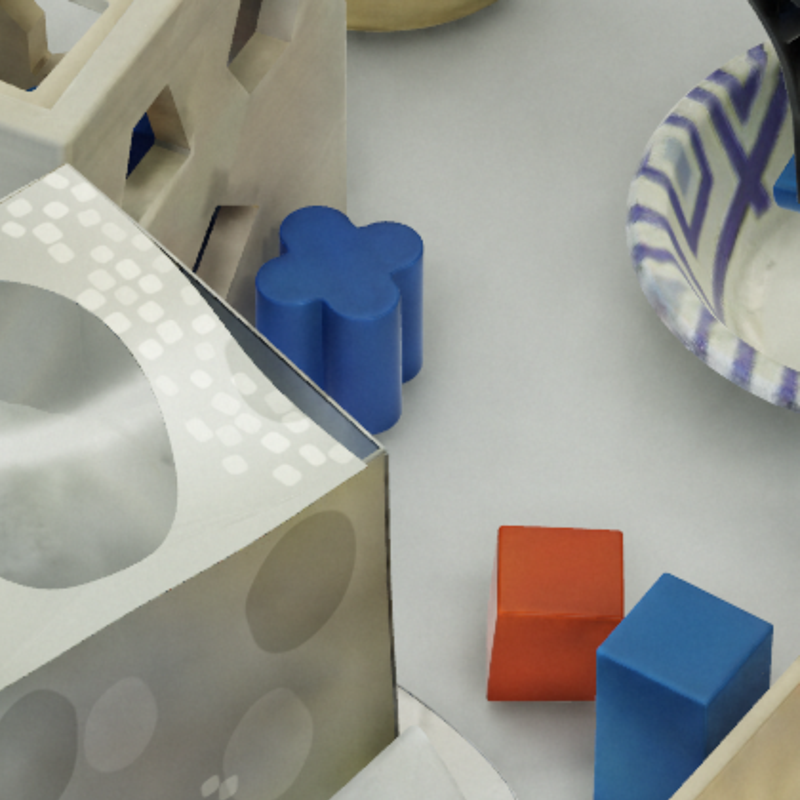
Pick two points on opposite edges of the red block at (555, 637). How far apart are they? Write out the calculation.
True size ≈ 4.1 cm
Opposite edges: (555, 528), (555, 700)
Size in pixels = 700 - 528 = 172 px
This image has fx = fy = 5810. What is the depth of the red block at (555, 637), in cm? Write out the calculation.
Distance = focal length × true size / size in pixels = 5810 × 4.1 / 172 = 138.5 cm
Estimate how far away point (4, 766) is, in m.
1.17
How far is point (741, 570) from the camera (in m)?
1.40
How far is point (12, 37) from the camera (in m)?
1.49
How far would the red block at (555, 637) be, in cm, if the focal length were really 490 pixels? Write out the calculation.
Distance = focal length × true size / size in pixels = 490 × 4.1 / 172 = 11.7 cm
